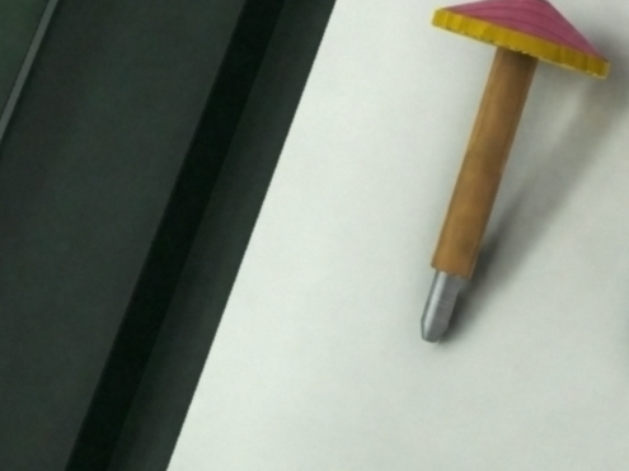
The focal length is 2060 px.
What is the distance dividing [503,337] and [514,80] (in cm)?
5.6

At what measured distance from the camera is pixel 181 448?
48.0cm

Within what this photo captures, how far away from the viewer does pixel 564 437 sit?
1.414 feet

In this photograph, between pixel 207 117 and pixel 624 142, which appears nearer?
pixel 624 142

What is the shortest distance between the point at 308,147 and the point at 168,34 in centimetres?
5.6

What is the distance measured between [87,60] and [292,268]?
0.092 m

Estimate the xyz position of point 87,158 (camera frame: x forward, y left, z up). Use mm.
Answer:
(523, 57, 19)

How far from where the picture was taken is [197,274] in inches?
20.09

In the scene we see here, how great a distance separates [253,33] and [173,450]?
0.106 m

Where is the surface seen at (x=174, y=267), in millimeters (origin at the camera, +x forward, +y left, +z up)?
(510, 34, -8)

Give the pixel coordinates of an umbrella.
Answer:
[510,78]

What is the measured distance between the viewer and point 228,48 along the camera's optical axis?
513 mm

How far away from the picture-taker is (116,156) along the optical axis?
0.519 metres

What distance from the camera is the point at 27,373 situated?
50.8 centimetres

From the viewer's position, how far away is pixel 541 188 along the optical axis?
1.494 ft

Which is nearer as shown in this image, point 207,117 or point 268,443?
point 268,443

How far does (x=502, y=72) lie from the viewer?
0.444 m
